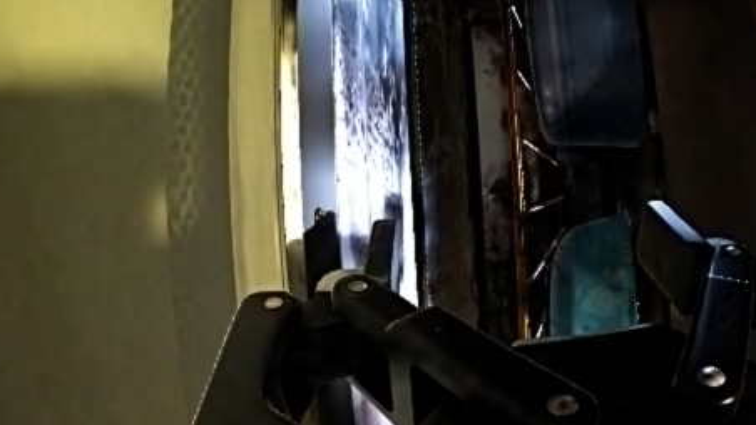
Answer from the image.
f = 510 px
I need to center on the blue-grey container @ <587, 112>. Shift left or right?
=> From what I can see, right.
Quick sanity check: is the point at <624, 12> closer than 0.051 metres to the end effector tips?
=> No.
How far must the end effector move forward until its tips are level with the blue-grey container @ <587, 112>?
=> Estimated 0.06 metres.
